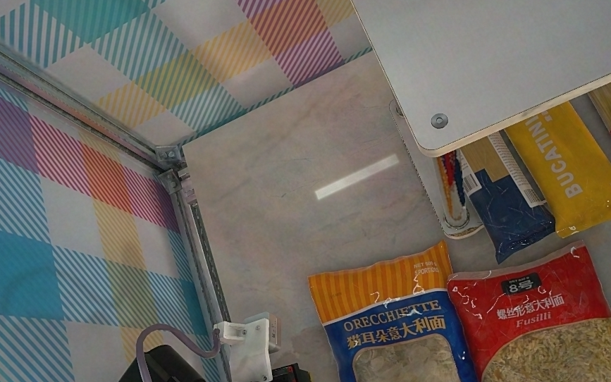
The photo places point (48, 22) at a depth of 603 mm.
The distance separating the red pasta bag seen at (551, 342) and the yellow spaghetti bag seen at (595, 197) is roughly 167 mm.
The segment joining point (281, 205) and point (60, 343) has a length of 350 mm.
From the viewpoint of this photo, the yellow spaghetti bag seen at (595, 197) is 565 mm away.
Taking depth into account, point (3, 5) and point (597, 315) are 710 mm apart.
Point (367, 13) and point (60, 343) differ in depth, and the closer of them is point (367, 13).
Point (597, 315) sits 586 mm from the camera.
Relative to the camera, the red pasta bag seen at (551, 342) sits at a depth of 589 mm.
